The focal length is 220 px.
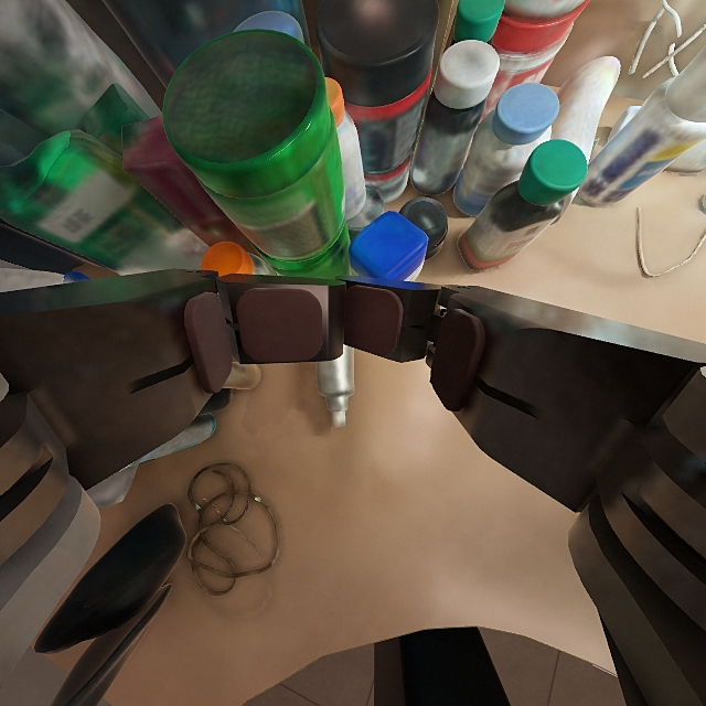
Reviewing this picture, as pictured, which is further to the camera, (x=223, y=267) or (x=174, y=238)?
(x=174, y=238)

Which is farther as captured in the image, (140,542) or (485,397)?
(140,542)

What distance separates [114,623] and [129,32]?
22.14 inches

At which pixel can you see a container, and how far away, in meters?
(386, 184), 0.267 meters

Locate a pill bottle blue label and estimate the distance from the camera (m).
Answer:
(624, 160), 0.226 m

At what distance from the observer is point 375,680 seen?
34.5 cm

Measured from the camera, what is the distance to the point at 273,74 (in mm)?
119

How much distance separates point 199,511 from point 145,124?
1.249 ft

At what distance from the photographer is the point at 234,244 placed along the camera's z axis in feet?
0.63

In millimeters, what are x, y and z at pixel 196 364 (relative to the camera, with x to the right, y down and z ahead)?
(-44, 3, 61)

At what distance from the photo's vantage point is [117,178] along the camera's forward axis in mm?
191

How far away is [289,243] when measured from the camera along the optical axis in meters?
0.17

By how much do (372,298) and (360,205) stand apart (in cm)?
21.8

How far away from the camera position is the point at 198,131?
119 mm

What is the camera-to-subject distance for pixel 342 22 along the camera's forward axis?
0.579 feet

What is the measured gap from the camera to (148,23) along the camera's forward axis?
0.657 ft

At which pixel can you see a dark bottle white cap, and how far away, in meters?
(442, 130), 0.222 meters

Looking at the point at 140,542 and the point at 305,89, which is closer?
the point at 305,89

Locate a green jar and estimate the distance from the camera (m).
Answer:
[270,102], 0.116 m

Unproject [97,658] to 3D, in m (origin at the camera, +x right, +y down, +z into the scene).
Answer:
(-0.232, 0.277, 0.200)

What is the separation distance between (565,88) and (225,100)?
371mm
